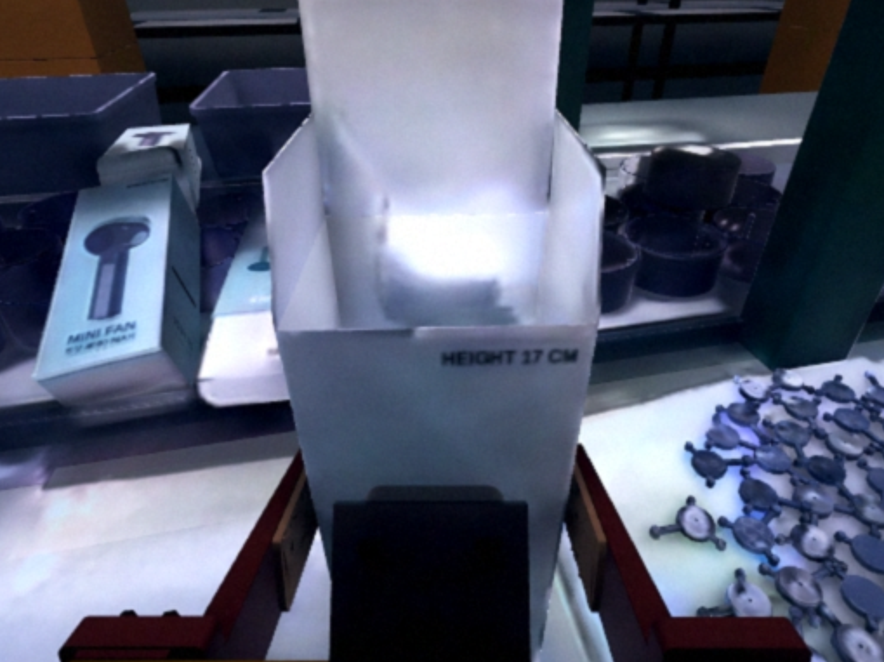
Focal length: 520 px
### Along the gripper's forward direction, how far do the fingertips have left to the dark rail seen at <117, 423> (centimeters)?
14.1 cm

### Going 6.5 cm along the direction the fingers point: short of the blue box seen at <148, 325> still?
Yes

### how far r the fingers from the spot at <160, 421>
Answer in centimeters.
24.0 cm

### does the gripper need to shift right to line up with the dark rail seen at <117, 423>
No

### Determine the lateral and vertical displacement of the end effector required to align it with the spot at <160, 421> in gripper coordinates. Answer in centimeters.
Left 17.8 cm; down 6.8 cm

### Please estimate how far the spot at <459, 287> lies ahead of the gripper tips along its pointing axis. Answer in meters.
0.028 m

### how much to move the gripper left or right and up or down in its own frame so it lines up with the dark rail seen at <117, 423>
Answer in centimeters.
Left 20.1 cm; down 6.6 cm

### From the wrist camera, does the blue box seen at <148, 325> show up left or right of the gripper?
Left

